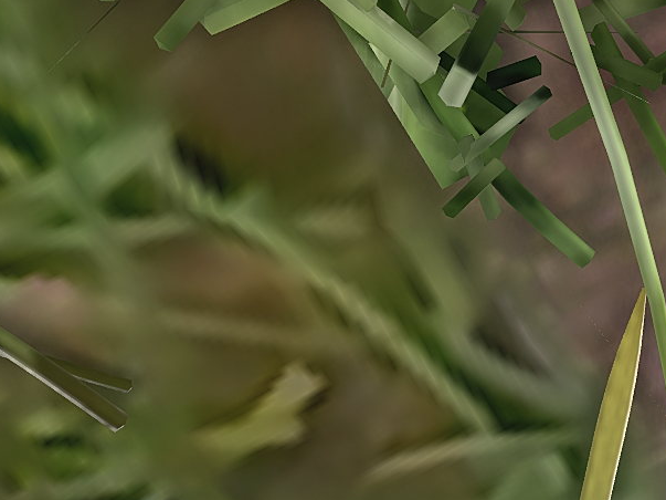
Input: Depth reading at the loose leaf located at (622, 375) (m)? Answer in a sentence.
Output: The camera is 0.22 metres from the loose leaf located at (622, 375).
Input: What depth would a depth sensor at the camera report for the point at (655, 138) (m)? Tell me briefly.
Output: Looks like 0.19 metres.
Input: What's the spatial distance between the loose leaf located at (622, 375) and the point at (657, 150) (m)? Answer in a sentence.
Output: It's about 0.05 metres.
